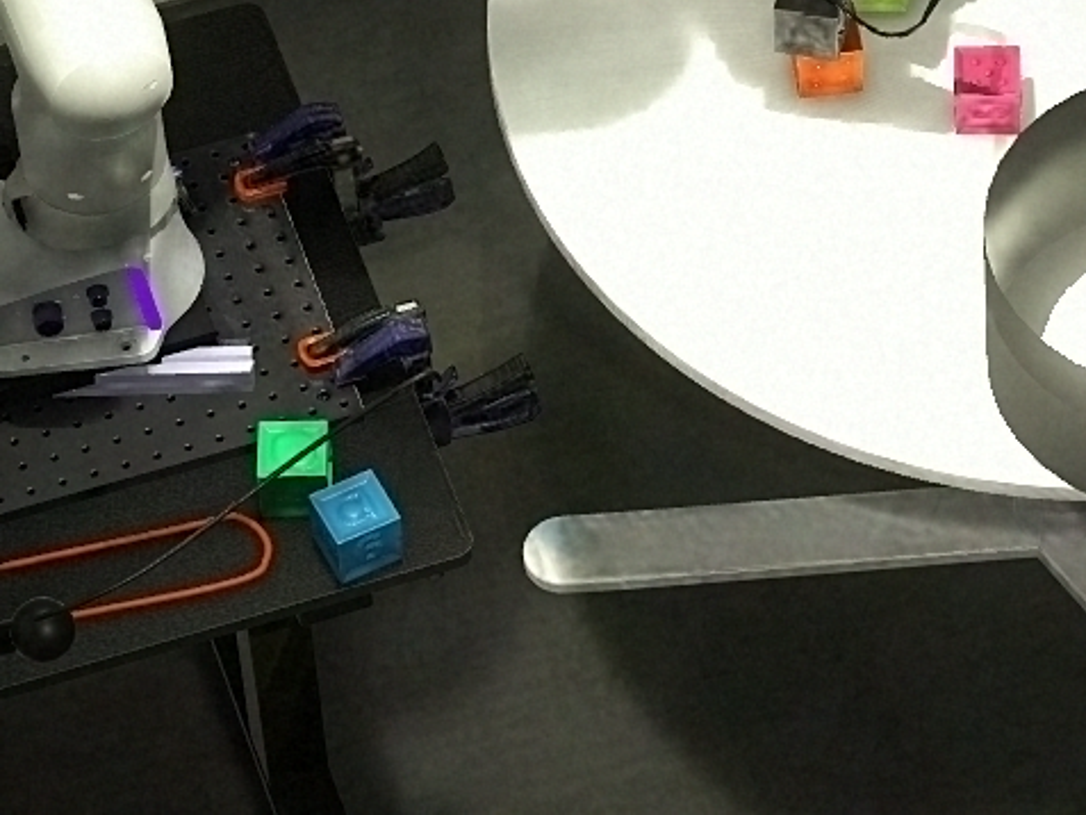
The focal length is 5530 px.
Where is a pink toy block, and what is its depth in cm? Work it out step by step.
Pixel: (982, 105)
Edges: (988, 45), (988, 134)
Apparent span = 134 - 45 = 89 px
Actual span: about 7.3 cm
Depth = focal length * actual span / apparent span = 5530 * 7.3 / 89 = 453.6 cm
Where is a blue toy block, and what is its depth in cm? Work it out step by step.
Pixel: (349, 529)
Edges: (337, 482), (375, 570)
Apparent span = sqrt((375 - 337)^2 + (570 - 482)^2) = 96 px
Actual span: about 7.4 cm
Depth = focal length * actual span / apparent span = 5530 * 7.4 / 96 = 426.3 cm
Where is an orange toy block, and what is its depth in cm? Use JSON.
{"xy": [816, 76], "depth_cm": 454.1}
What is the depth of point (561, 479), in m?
5.236
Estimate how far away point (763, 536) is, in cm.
516.6
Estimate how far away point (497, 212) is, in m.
5.435
